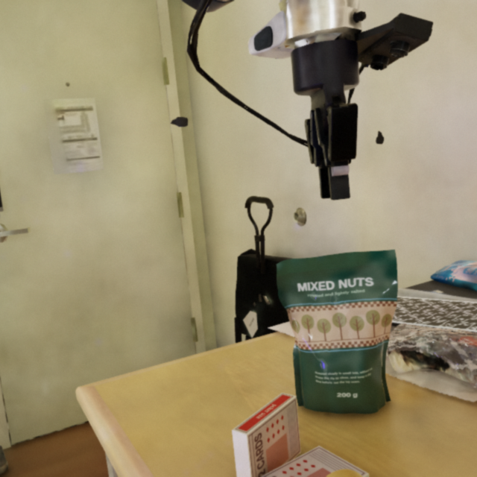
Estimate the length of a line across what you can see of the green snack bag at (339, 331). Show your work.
Physical size ≈ 19.4 cm
Endpoints: (335, 254), (344, 413)
Size in pixels = √((344 - 335)² + (413 - 254)²) = 159 px
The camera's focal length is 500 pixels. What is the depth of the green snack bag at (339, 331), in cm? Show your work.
Depth = focal length × physical size / size in pixels = 500 × 19.4 / 159 = 61.0 cm
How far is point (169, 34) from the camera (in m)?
2.33
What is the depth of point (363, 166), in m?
1.43
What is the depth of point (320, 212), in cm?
163.9
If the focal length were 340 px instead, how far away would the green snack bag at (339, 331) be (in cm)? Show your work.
Depth = focal length × physical size / size in pixels = 340 × 19.4 / 159 = 41.5 cm
